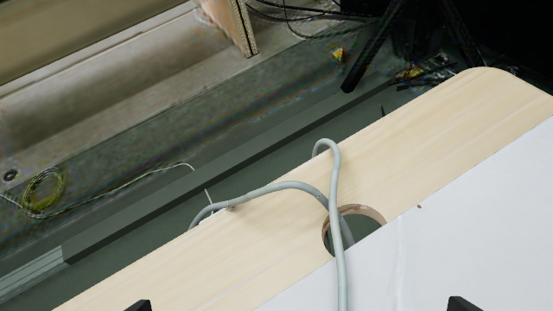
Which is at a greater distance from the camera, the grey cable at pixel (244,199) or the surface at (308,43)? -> surface at (308,43)
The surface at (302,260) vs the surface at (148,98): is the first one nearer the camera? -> yep
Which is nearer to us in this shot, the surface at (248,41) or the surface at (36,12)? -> surface at (36,12)
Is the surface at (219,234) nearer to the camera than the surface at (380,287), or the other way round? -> surface at (380,287)
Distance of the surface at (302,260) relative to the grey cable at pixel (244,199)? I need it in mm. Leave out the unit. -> 74
